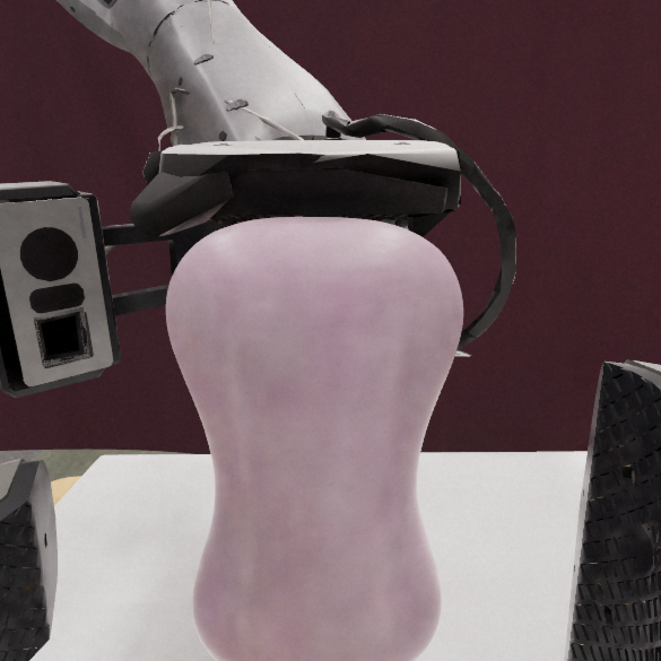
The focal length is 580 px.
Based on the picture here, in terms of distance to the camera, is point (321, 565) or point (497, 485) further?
point (497, 485)

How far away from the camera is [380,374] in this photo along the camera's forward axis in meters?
0.092

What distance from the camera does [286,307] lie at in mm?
89

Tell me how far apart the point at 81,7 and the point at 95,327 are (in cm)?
33.7

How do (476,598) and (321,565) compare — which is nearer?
(321,565)

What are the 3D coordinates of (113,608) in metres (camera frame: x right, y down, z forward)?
(-0.130, 0.166, 0.352)

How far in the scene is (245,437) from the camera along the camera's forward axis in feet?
0.315

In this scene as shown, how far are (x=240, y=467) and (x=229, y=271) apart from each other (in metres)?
0.034

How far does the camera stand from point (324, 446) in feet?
0.311

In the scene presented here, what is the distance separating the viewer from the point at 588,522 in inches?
2.74

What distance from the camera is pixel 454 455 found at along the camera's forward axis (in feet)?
1.727

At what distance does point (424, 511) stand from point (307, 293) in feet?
1.276

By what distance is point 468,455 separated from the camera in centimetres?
52.6

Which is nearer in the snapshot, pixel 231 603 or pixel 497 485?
pixel 231 603

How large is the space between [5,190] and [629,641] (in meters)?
0.192

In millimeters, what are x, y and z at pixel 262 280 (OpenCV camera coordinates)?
(-10, -8, 89)

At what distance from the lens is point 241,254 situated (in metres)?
0.090

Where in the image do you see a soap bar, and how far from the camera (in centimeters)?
(338, 597), 10.5 centimeters
